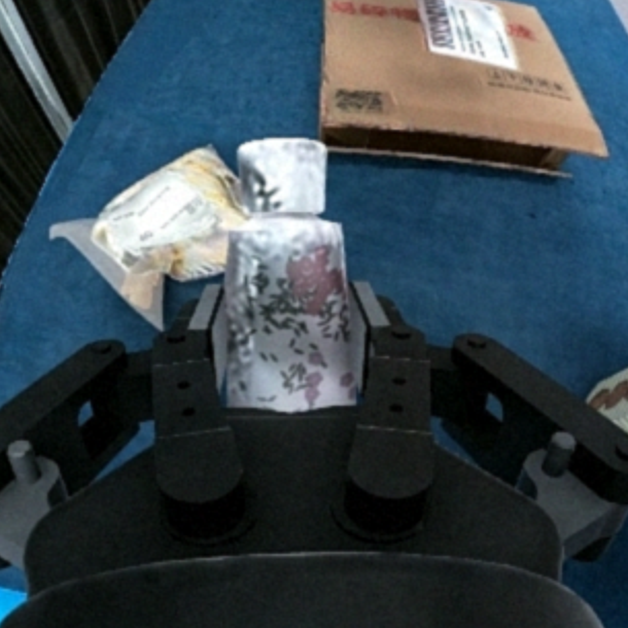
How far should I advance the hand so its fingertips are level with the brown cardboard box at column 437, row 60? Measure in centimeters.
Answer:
About 20.0 centimeters, forward only.
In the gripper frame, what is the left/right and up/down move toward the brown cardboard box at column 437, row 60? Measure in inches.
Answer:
It's 4.3 inches right and 4.3 inches up.
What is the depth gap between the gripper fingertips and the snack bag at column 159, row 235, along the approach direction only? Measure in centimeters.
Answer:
12.5 centimeters ahead.
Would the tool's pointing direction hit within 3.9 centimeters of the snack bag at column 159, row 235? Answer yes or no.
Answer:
no
